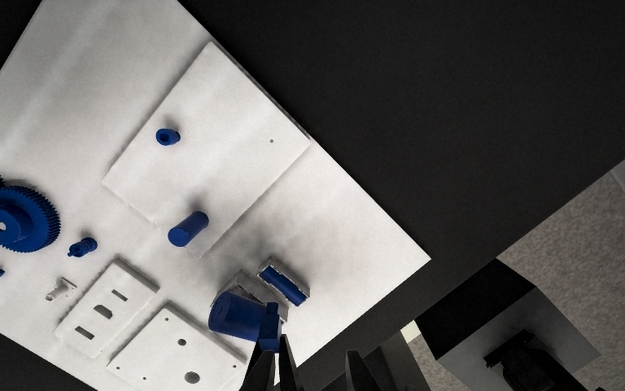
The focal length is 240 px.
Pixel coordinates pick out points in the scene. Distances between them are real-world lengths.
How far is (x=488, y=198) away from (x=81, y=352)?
18.19 inches

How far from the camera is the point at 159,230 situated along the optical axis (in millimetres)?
234

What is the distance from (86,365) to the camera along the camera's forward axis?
0.909 ft

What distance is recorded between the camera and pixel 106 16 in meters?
0.187

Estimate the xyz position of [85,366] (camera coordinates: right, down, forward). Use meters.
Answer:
(-0.258, 0.195, 0.278)

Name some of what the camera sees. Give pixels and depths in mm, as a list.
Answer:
- blue peg (185, 230): 181 mm
- large blue gear (37, 215): 218 mm
- blue stepped cylinder (76, 249): 222 mm

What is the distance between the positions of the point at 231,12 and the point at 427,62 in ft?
0.536

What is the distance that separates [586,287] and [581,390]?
4.980 feet

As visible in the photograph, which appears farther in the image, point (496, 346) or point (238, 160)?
point (496, 346)

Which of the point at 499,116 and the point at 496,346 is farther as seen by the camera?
the point at 496,346

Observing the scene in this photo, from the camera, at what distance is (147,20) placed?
0.615ft

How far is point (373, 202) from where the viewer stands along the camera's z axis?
229mm

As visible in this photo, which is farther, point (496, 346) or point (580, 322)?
point (580, 322)

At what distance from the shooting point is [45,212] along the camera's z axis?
0.218 meters

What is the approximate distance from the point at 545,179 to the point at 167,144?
0.335 meters

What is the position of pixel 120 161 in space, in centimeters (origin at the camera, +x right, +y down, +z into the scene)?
(-15.9, -2.8, 20.3)

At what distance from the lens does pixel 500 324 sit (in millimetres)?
278

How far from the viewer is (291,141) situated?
0.655 ft
